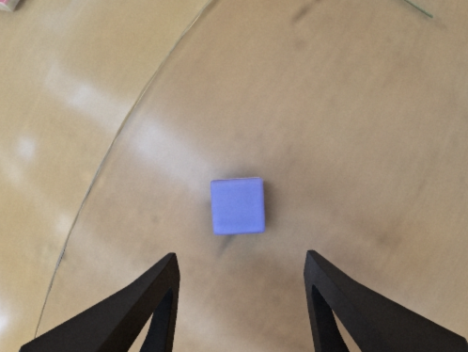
What advance is still needed to bring the fingertips level with the purple block seen at 242,209? About 4.0 centimeters along the axis.
What's the sideways correction so the jaws line up with the purple block seen at 242,209? 0.1 centimeters right, approximately.
Where does the purple block seen at 242,209 lie vertically with respect to the gripper's line of approach, according to the wrist camera? A correction of 0.2 centimeters up.
